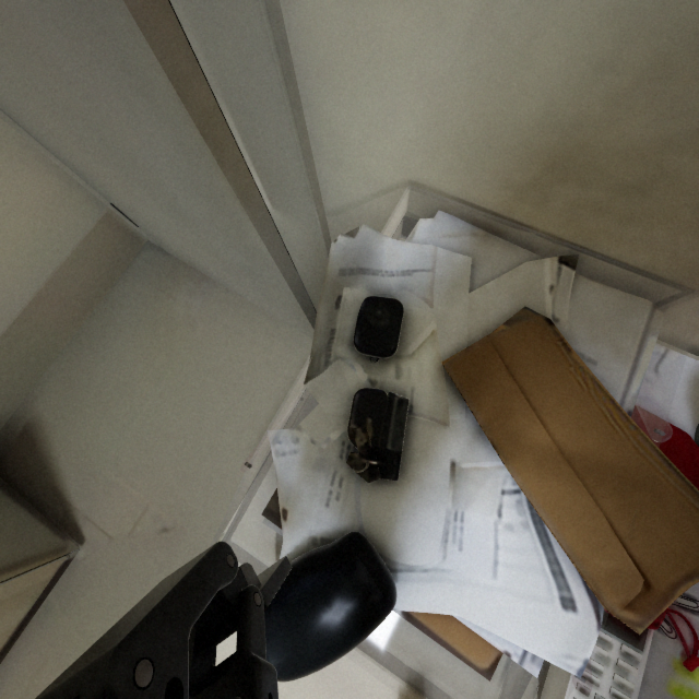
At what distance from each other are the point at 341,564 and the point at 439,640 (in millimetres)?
95

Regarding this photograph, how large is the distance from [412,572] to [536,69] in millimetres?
335

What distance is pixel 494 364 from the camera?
23.6 centimetres

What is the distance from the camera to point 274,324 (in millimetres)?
1127

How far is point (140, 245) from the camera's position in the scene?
4.125ft

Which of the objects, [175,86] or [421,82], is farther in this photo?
[175,86]

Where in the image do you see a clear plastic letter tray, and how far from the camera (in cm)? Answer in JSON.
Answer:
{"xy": [665, 297], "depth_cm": 24.8}

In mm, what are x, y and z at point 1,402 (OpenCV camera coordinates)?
(-1281, 195, 1071)

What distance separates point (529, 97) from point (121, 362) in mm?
1403

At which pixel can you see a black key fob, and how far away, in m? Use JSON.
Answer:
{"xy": [383, 315], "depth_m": 0.255}

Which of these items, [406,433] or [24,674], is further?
[24,674]

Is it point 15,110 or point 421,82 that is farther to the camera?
point 15,110

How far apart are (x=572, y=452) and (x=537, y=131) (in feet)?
0.737

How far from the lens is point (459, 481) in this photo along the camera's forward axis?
227mm

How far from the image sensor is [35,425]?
1102mm

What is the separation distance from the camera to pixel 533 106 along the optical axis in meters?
0.182

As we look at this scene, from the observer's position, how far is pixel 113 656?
0.064 metres

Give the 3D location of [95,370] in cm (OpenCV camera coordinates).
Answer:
(-99.4, 8.3, 113.9)

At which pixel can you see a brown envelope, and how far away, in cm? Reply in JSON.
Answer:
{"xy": [590, 454], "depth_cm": 21.1}

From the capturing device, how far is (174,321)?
1165 millimetres
